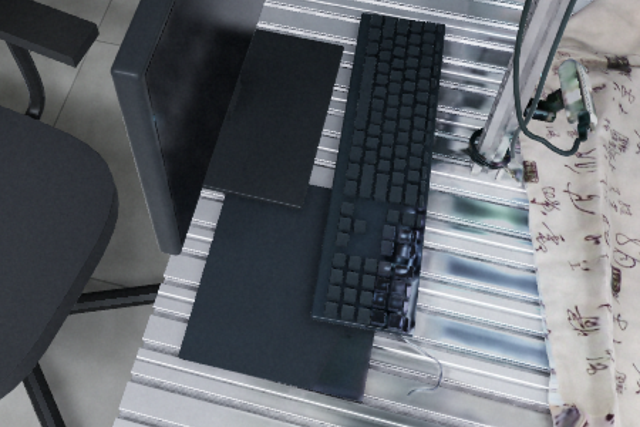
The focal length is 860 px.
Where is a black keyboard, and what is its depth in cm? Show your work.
Pixel: (366, 295)
Edges: (335, 165), (429, 180)
Size in pixels = sqrt((429 - 335)^2 + (180 - 165)^2) = 95 px
Physical size: about 11.6 cm
Distance from the camera = focal length * physical size / size in pixels = 860 * 11.6 / 95 = 105.0 cm
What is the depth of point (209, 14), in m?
0.811
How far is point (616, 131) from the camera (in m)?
1.100
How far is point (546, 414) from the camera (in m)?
0.931
